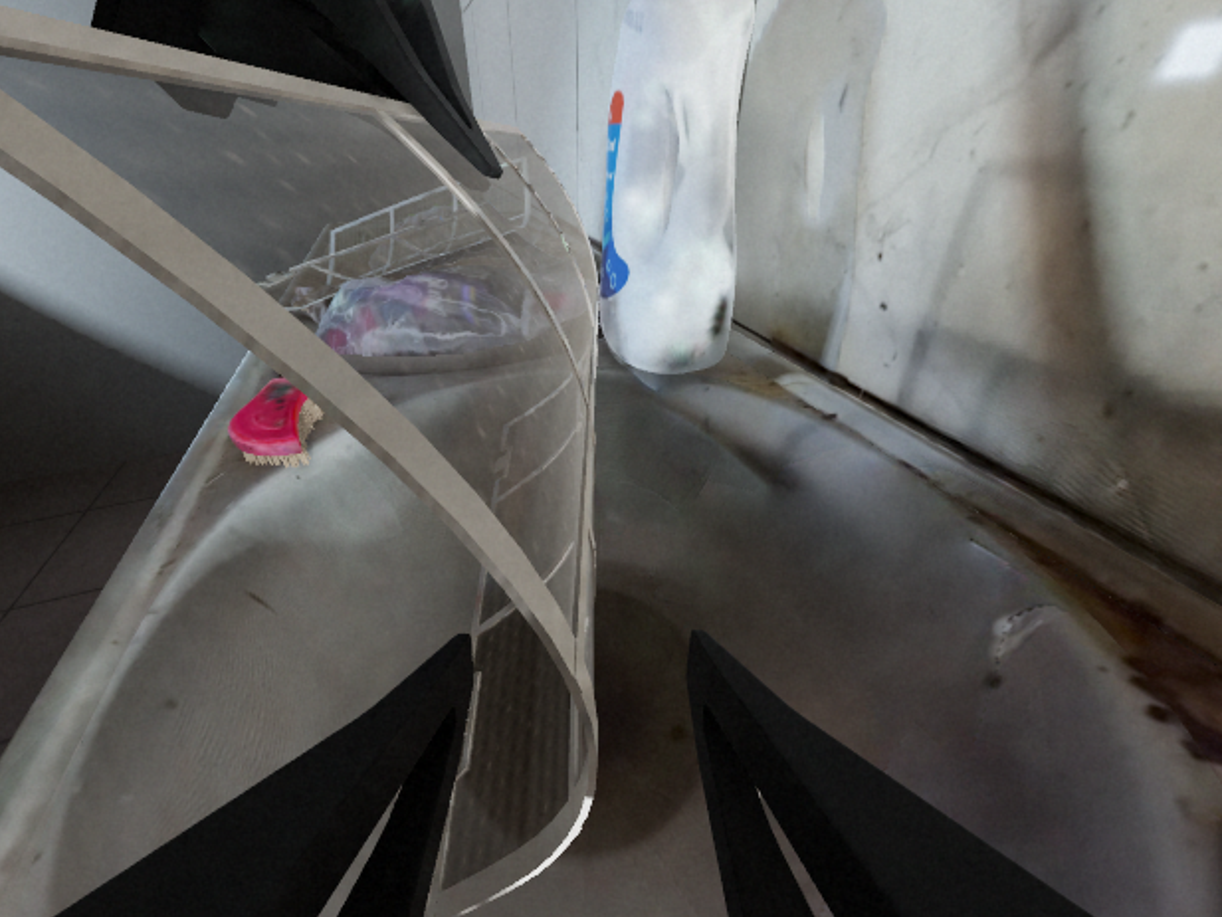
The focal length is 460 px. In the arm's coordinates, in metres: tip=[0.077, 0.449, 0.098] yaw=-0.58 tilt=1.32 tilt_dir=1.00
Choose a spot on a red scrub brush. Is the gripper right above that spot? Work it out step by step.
Red scrub brush: pixel (274, 436)
Going straight down, the gripper lands at: (580, 710)
Gap right in the image ≈ -0.216 m
Gap up in the image ≈ 0.203 m
Image right, in the arm's axes = (cos(yaw), sin(yaw)) = (cos(-0.58), sin(-0.58)) = (0.836, -0.548)
Image up, in the arm's axes = (-sin(yaw), cos(yaw)) = (0.548, 0.836)
Move = gap right × image right + gap up × image up = -0.216 × (0.836, -0.548) + 0.203 × (0.548, 0.836) = (-0.069, 0.288) m
Target = tip + move = (0.077, 0.449) + (-0.069, 0.288) = (0.008, 0.737) m
Length of the move = √((-0.069)² + 0.288²) = 0.296 m
Lined up (within 0.02 m)? 0.296 ≥ 0.02, so no
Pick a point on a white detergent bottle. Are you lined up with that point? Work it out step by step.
White detergent bottle: pixel (668, 14)
Going straight down, the gripper lands at: (580, 710)
Gap right in the image ≈ 0.058 m
Gap up in the image ≈ 0.382 m
Image right, in the arm's axes = (cos(yaw), sin(yaw)) = (cos(-0.58), sin(-0.58)) = (0.836, -0.548)
Image up, in the arm's axes = (-sin(yaw), cos(yaw)) = (0.548, 0.836)
Move = gap right × image right + gap up × image up = 0.058 × (0.836, -0.548) + 0.382 × (0.548, 0.836) = (0.258, 0.288) m
Target = tip + move = (0.077, 0.449) + (0.258, 0.288) = (0.335, 0.737) m
Length of the move = √(0.258² + 0.288²) = 0.387 m
Lined up (within 0.02 m)? 0.387 ≥ 0.02, so no
